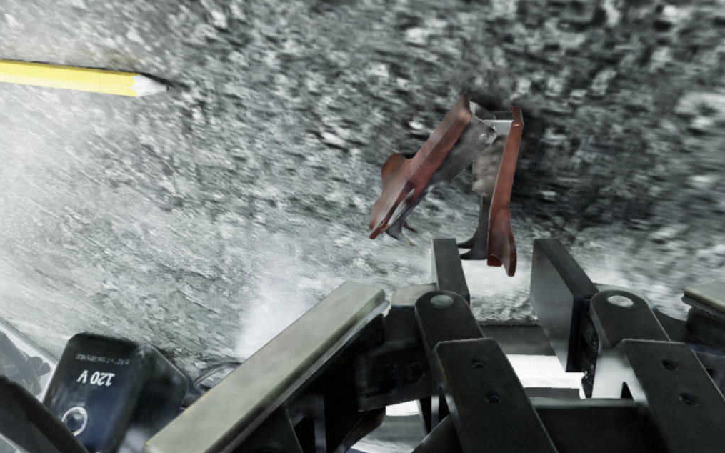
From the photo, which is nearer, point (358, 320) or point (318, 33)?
point (358, 320)

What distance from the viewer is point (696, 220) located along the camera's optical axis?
7.40 inches

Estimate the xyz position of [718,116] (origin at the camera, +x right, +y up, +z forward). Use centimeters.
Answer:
(9.5, 2.9, 15.0)

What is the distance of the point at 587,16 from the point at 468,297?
7.3cm

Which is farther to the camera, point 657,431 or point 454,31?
point 454,31

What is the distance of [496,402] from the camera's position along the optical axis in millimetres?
87

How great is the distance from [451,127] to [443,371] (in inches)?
3.19

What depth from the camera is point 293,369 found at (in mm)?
97

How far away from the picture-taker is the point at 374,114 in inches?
7.07

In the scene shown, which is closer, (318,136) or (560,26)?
(560,26)

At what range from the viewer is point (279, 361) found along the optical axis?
3.88 inches

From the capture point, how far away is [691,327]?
0.384ft

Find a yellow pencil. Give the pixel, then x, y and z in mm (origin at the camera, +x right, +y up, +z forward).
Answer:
[122,86], at (-78, 46, 184)

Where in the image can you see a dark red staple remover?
(475, 135)

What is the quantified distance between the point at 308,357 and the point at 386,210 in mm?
81

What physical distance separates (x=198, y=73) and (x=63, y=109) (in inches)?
2.76

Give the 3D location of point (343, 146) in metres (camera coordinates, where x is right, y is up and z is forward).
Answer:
(-0.006, 0.028, 0.196)

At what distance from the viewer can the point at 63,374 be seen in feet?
1.531

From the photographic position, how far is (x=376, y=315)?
11.9 cm
